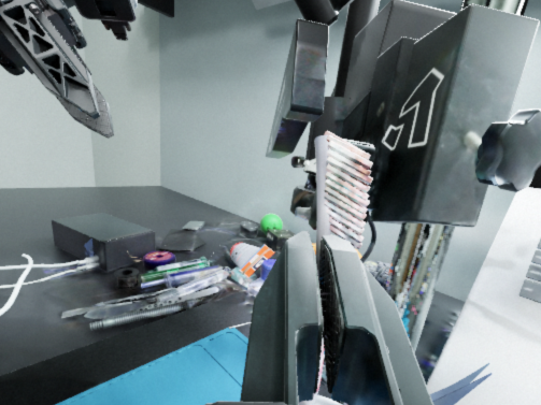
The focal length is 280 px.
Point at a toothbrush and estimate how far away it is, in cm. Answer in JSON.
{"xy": [339, 162], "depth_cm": 8.9}
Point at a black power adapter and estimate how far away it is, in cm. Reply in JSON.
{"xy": [112, 245], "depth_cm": 41.6}
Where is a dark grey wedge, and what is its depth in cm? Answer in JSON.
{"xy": [172, 240], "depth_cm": 56.8}
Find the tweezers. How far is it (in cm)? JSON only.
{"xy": [439, 400], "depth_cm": 10.7}
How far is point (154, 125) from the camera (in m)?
1.10
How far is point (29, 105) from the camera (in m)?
1.37
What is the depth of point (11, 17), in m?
0.18
